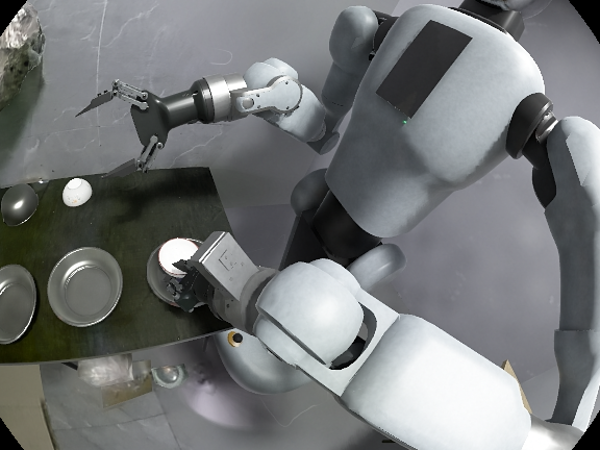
Prompt: Distance from camera to the white bowl at (x=74, y=192) minus distance to the surface at (x=443, y=148): what is it? I need it in centimeters. Digits only.
Response: 15.8

Prompt: Distance from camera to the surface at (x=89, y=196) minus distance to the surface at (x=370, y=101): what is it? I need it in centimeters. Digits only.
Response: 14.0

Prompt: Distance from camera to the large steel plate at (x=76, y=286) minus distance to the surface at (x=480, y=40): what is it? I need it in centimeters. Digits only.
Response: 14.4

Prompt: Distance from camera to the surface at (x=407, y=199) minus distance to the surface at (x=429, y=73): what is it? I need it in centimeters. Digits only.
Response: 9.0

Prompt: Tell me the distance between the camera and the steel bowl at (x=23, y=198). I need it in centimeters. Digits only.
Response: 30.0

Prompt: depth of the surface at (x=246, y=90)
I need it in centimeters. Digits only.
Response: 28.9

Prompt: how far away is the surface at (x=407, y=199) from the surface at (x=480, y=40)
I need it in centimeters. Digits only.
Response: 24.4

Prompt: I'd like to know the distance between the steel bowl at (x=23, y=198) and the large steel plate at (x=76, y=286). I need it in centimeters. Digits only.
Response: 28.9

